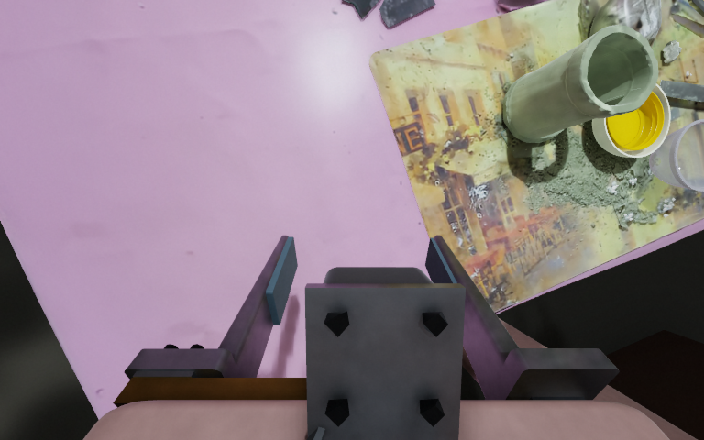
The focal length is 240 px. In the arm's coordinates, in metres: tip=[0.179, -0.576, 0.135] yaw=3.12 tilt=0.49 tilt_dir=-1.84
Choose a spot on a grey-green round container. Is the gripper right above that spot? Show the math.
Grey-green round container: at (608, 77)
Going straight down, the gripper lands at: (344, 233)
Gap right in the picture: about 0.232 m
Gap up in the picture: about 0.144 m
Picture right, in the arm's axes = (cos(yaw), sin(yaw)) = (cos(3.12), sin(3.12)) = (-1.000, 0.022)
Picture up, in the arm's axes = (-sin(yaw), cos(yaw)) = (-0.022, -1.000)
Move = gap right * picture right + gap up * picture up = 0.232 * (-1.000, 0.022) + 0.144 * (-0.022, -1.000) = (-0.235, -0.139) m
New position = tip + move = (0.179, -0.576) + (-0.235, -0.139) = (-0.056, -0.715) m
Distance to move = sqrt((-0.235)^2 + (-0.139)^2) = 0.273 m
Lined up (within 0.02 m)? 0.273 >= 0.02, so no
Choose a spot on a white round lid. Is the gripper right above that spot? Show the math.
White round lid: at (605, 137)
Going straight down, the gripper lands at: (344, 233)
Gap right in the picture: about 0.268 m
Gap up in the picture: about 0.099 m
Picture right, in the arm's axes = (cos(yaw), sin(yaw)) = (cos(3.12), sin(3.12)) = (-1.000, 0.022)
Picture up, in the arm's axes = (-sin(yaw), cos(yaw)) = (-0.022, -1.000)
Move = gap right * picture right + gap up * picture up = 0.268 * (-1.000, 0.022) + 0.099 * (-0.022, -1.000) = (-0.270, -0.093) m
New position = tip + move = (0.179, -0.576) + (-0.270, -0.093) = (-0.091, -0.669) m
Distance to move = sqrt((-0.270)^2 + (-0.093)^2) = 0.286 m
Lined up (within 0.02 m)? 0.286 >= 0.02, so no
